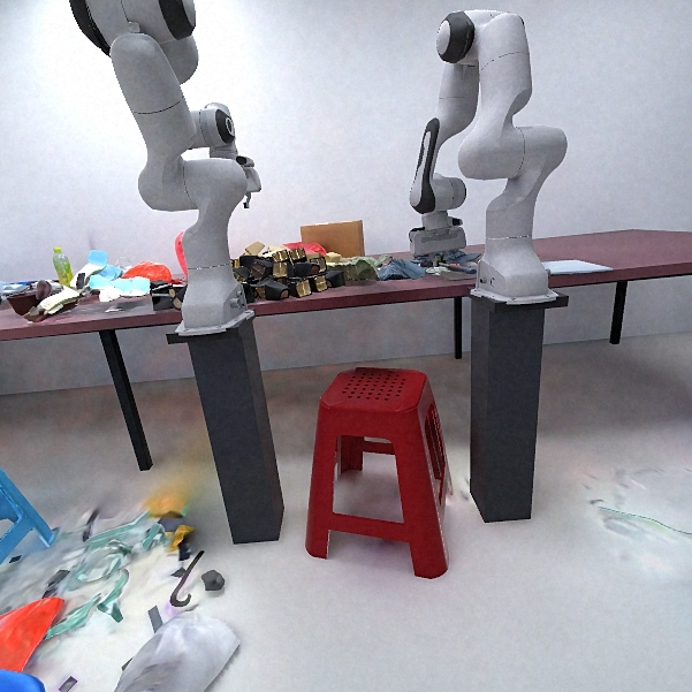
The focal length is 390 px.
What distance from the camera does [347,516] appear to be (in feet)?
3.571

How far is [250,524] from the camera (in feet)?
3.902

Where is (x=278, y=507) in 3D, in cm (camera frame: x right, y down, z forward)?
(-21.5, 50.9, 124.5)

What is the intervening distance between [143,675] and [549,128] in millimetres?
1471

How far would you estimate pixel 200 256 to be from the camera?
0.951 metres

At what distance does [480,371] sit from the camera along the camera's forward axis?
43.60 inches

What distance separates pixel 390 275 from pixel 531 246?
56.8 centimetres

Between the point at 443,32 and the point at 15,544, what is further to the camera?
the point at 15,544

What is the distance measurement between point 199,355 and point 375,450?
73.4cm

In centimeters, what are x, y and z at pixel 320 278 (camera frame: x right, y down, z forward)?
(-9.0, -23.9, 139.2)

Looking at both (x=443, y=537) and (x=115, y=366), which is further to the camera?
(x=115, y=366)

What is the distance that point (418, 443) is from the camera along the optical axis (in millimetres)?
1008

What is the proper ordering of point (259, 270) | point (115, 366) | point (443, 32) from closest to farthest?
1. point (443, 32)
2. point (259, 270)
3. point (115, 366)

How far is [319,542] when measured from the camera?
3.703 feet

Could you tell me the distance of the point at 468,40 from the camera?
3.061ft

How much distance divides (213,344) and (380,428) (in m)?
0.478

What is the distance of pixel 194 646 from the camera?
860 mm
